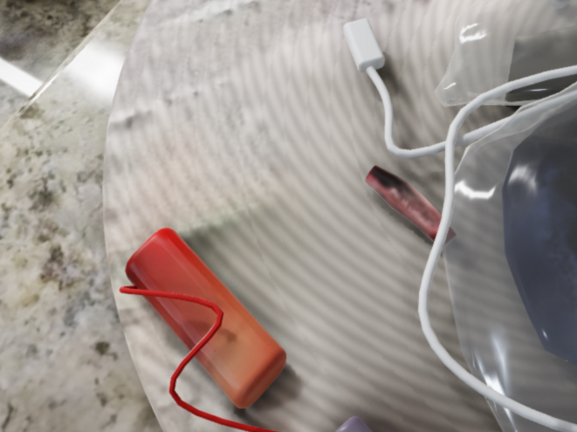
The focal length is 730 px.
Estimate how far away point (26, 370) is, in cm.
27.1
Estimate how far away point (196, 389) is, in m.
0.255
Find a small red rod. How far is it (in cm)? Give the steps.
Pixel: (394, 195)
Opposite edges: (397, 211), (416, 189)
Size in pixels = √((416 - 397)² + (211 - 189)²) = 29 px
Physical size ≈ 1.1 cm
Distance from the camera = focal length × physical size / size in pixels = 730 × 1.1 / 29 = 27.7 cm
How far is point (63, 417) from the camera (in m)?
0.262
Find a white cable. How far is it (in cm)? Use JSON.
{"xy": [357, 38], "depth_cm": 29.4}
